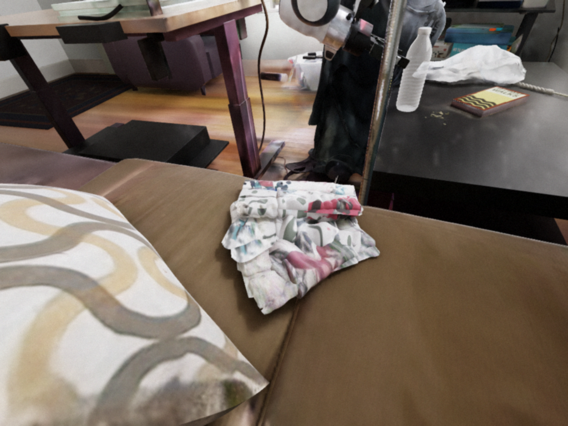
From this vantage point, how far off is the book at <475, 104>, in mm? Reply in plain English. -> I'd say 733 millimeters.
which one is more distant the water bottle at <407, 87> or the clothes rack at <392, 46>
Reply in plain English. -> The water bottle is further.
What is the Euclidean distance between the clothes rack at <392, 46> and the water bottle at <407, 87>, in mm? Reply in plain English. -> Straight line: 306 millimeters.
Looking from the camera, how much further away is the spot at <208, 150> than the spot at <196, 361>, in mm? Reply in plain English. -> I'd say 1127 millimeters.
